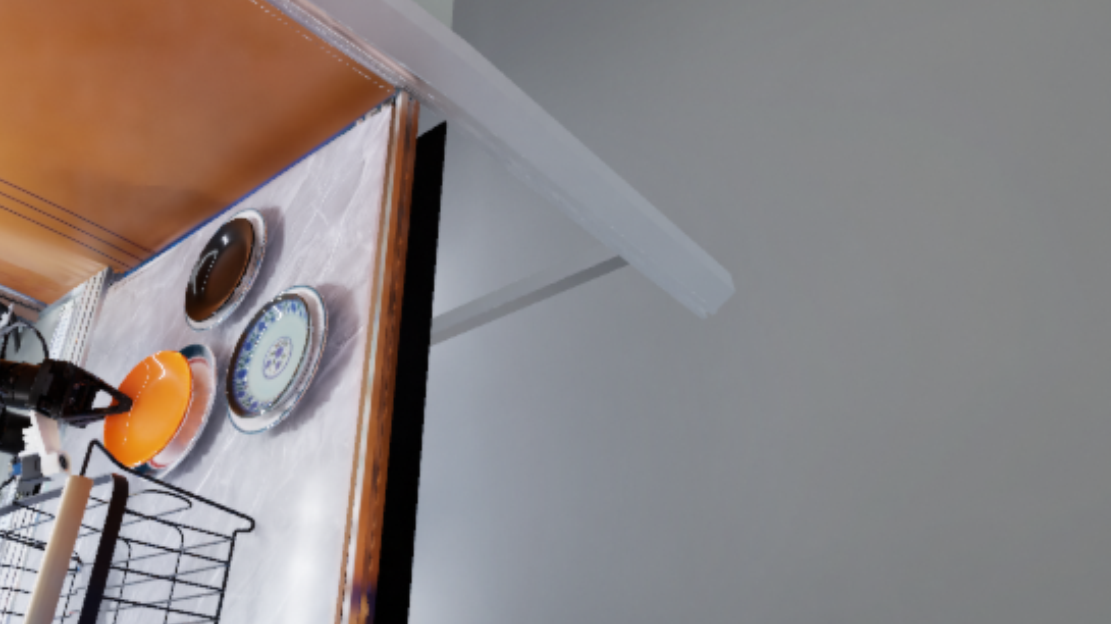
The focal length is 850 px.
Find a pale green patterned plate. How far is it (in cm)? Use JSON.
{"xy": [278, 366], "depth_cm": 96.2}
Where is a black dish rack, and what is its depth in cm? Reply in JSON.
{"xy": [54, 557], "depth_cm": 69.8}
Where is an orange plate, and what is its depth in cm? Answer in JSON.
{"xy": [168, 372], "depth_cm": 108.1}
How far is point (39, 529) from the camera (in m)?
1.243
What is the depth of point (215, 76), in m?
1.095
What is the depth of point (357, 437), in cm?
85.3
